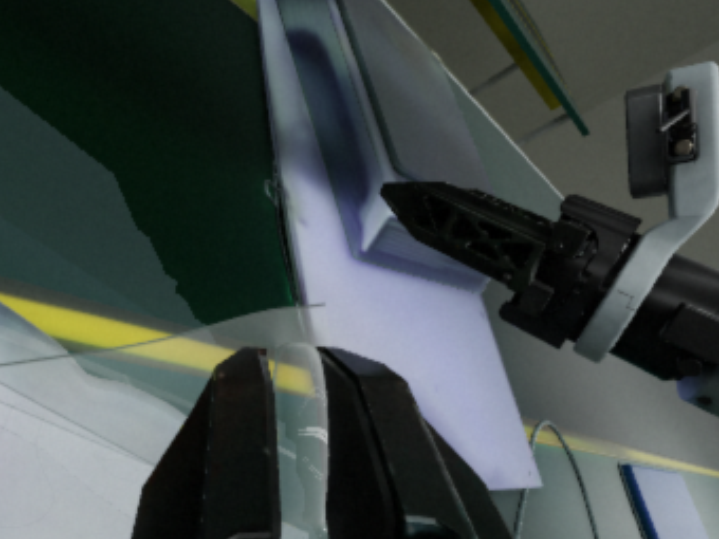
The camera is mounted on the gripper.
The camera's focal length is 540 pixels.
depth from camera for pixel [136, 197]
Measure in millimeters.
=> about 291 millimeters
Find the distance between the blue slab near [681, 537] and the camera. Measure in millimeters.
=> about 961 millimeters
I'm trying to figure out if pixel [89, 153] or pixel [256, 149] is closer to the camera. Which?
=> pixel [89, 153]
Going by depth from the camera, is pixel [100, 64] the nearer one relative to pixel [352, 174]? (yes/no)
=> yes
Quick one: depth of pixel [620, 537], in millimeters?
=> about 757 millimeters
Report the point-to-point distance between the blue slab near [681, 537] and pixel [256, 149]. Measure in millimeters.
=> about 940 millimeters
